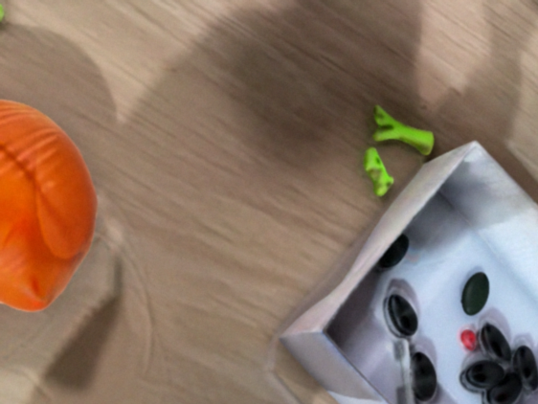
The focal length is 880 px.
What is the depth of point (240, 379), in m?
0.23
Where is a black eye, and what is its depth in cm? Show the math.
Position in the image: (522, 357)
Edge pixels: (520, 346), (531, 390)
Size in pixels = sqrt((531 - 520)^2 + (390 - 346)^2) = 45 px
True size ≈ 1.3 cm
Depth = focal length * true size / size in pixels = 880 * 1.3 / 45 = 25.4 cm
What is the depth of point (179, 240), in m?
0.23
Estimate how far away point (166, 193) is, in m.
0.23
